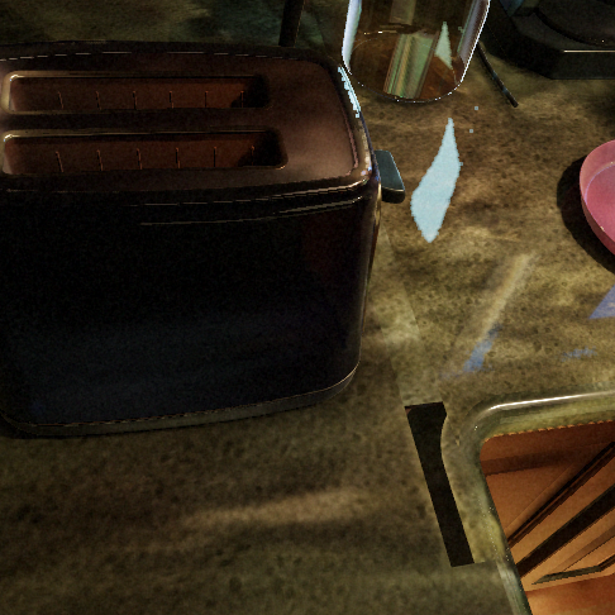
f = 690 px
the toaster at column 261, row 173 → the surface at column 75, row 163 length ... 0.10 meters
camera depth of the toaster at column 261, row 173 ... 0.36 meters
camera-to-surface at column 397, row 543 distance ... 0.44 meters
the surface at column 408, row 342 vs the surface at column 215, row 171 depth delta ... 0.17 meters
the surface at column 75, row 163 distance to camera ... 0.38 meters
